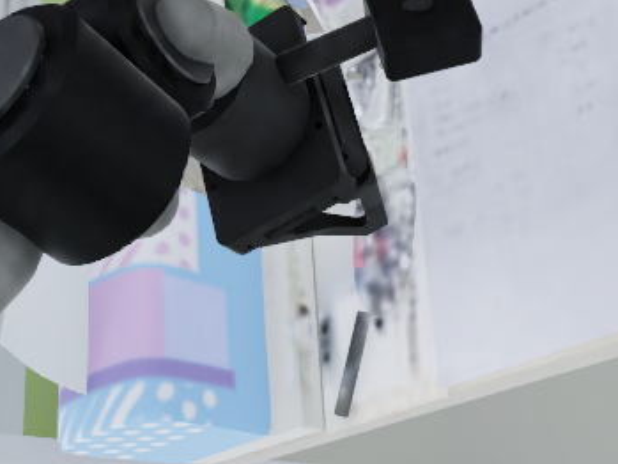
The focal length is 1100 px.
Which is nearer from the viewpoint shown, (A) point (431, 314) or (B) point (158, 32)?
(B) point (158, 32)

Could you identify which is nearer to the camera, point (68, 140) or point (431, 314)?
point (68, 140)

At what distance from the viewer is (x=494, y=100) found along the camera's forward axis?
0.643 m

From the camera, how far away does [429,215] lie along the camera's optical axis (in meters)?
0.662

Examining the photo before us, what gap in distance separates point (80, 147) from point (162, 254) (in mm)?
367

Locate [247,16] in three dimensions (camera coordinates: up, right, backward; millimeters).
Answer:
(157, -45, -810)

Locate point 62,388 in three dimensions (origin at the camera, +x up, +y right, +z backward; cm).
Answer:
(-9.6, -15.1, -69.5)

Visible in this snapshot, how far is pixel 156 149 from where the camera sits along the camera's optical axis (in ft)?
1.103

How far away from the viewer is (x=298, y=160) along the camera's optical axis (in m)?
0.470

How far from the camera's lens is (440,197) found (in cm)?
65.9

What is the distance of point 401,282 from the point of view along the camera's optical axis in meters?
0.666

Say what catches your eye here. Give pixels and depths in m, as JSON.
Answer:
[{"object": "flat whitish sheet", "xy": [409, 355], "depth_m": 0.653}]

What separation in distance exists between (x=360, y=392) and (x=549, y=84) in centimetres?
21.8

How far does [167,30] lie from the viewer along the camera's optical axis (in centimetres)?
37.9

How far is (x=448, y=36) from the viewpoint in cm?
44.0

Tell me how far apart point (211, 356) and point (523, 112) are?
0.239 meters

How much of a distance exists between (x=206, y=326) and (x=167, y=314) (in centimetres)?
3.0
